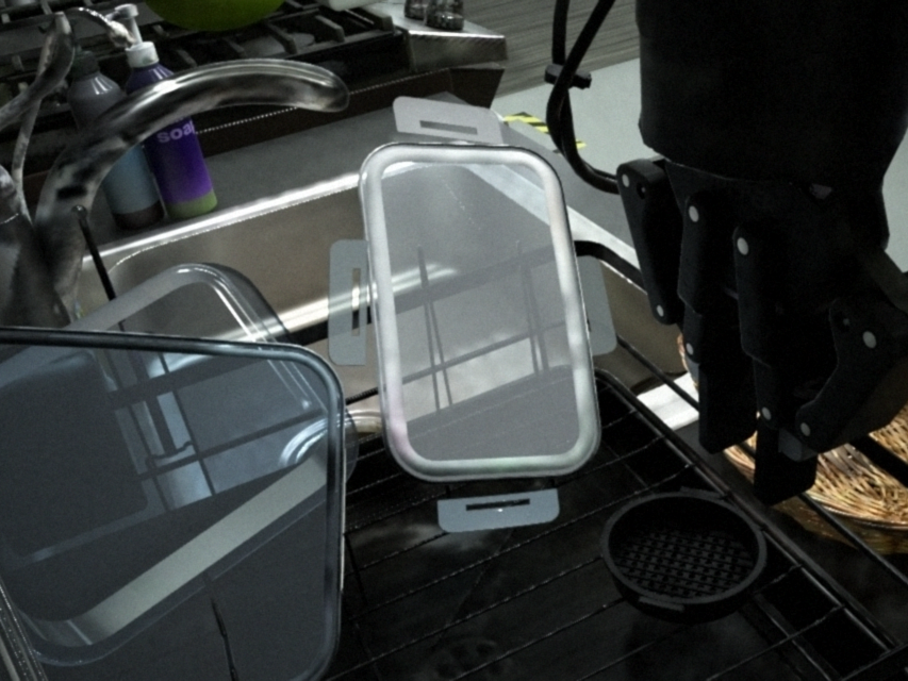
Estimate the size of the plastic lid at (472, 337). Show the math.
Actual span ≈ 20.5 cm
Opposite edges: (472, 105), (472, 482)
Apparent span = 482 - 105 = 377 px
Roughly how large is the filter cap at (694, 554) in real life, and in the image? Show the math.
Actual span ≈ 6.9 cm
Opposite edges: (612, 576), (764, 536)
Apparent span = √((764 - 612)² + (576 - 536)²) = 157 px
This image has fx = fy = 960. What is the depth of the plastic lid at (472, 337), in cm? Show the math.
Depth = focal length · actual span / apparent span = 960 · 20.5 / 377 = 52.2 cm
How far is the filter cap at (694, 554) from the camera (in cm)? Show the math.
Depth = focal length · actual span / apparent span = 960 · 6.9 / 157 = 42.2 cm
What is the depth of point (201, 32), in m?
1.274
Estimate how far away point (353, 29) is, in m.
1.277
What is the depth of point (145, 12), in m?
1.398
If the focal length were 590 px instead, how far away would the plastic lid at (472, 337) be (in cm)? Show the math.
Depth = focal length · actual span / apparent span = 590 · 20.5 / 377 = 32.1 cm
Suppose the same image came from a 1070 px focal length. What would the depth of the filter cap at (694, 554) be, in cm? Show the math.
Depth = focal length · actual span / apparent span = 1070 · 6.9 / 157 = 47.0 cm
